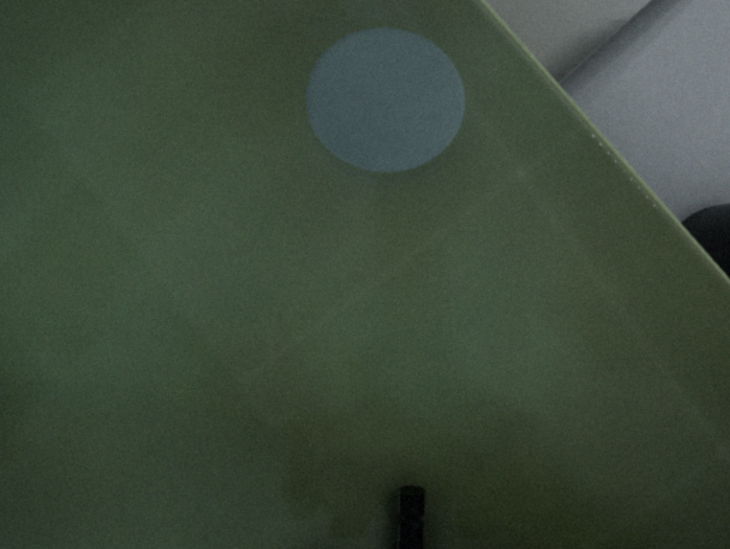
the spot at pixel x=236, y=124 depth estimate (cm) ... 14.6
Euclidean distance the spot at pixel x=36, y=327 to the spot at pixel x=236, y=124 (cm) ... 6.2
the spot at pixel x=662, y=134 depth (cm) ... 61.1
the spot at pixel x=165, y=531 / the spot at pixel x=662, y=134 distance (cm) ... 59.1
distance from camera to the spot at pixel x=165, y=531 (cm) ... 15.1
